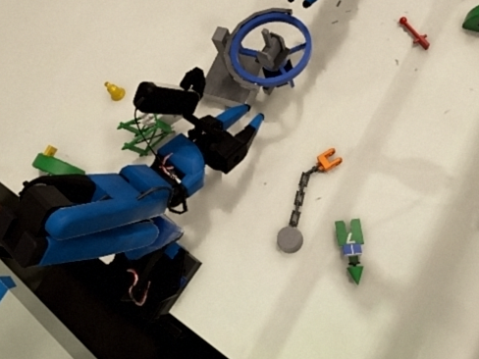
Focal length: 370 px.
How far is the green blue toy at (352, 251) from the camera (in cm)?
43.2
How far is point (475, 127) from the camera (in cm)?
50.6
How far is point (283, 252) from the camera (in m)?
0.495
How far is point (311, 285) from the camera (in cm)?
47.3
